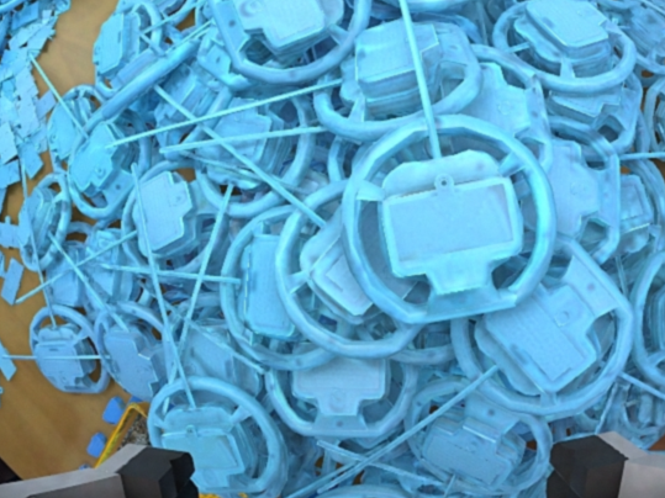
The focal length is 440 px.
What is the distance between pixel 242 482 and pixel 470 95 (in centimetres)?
30.0

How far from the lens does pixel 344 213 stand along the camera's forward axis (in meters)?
0.211

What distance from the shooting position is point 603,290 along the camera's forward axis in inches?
7.86

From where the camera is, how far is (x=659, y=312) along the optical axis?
0.727 ft

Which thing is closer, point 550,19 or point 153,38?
point 550,19

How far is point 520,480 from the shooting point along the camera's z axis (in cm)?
25.2

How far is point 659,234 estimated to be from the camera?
24.3 centimetres

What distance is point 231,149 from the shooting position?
0.265 meters

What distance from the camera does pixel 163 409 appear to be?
291mm

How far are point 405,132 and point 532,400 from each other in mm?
168

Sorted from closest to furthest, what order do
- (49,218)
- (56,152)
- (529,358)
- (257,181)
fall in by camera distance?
(529,358) < (257,181) < (49,218) < (56,152)

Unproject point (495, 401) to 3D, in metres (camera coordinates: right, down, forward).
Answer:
(0.095, 0.091, 0.233)

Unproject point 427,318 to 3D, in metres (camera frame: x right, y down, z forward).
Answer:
(0.047, 0.035, 0.209)

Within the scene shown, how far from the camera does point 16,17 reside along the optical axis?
1.367ft

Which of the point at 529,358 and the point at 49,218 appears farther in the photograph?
the point at 49,218

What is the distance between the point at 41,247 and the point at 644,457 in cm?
47.7

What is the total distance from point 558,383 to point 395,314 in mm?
96
